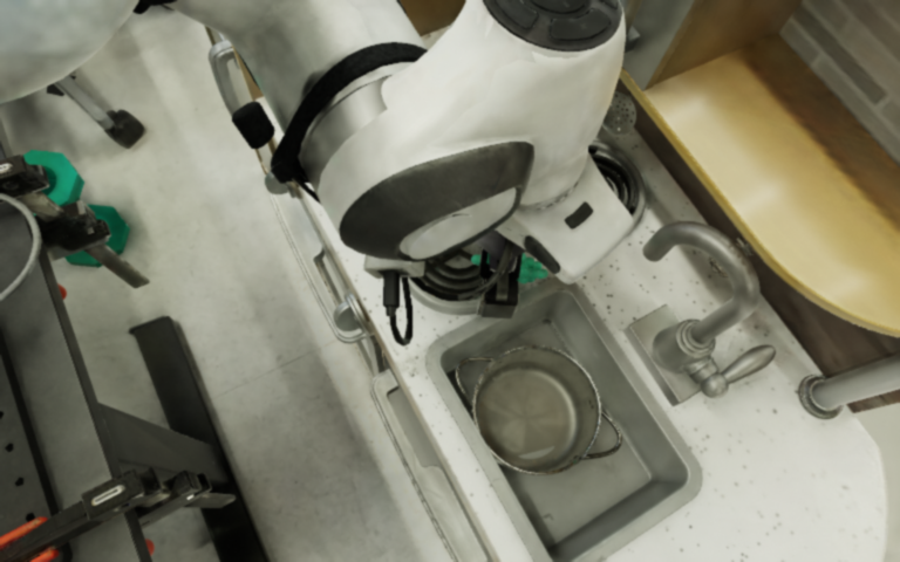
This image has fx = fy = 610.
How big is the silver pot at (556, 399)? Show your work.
Physical size ≈ 13.0 cm
Opposite edges: (512, 349), (565, 469)
Size in the image = sqrt((565 - 512)^2 + (469 - 349)^2) = 131 px
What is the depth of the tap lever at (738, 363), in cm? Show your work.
Physical size ≈ 7.4 cm
Opposite edges: (700, 389), (766, 345)
Size in the image = sqrt((766 - 700)^2 + (389 - 345)^2) = 79 px
Depth = focal length * physical size / size in the image = 610 * 7.4 / 79 = 57.1 cm
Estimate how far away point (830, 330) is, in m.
0.600
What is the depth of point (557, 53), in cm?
27.1
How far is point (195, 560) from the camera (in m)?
1.040
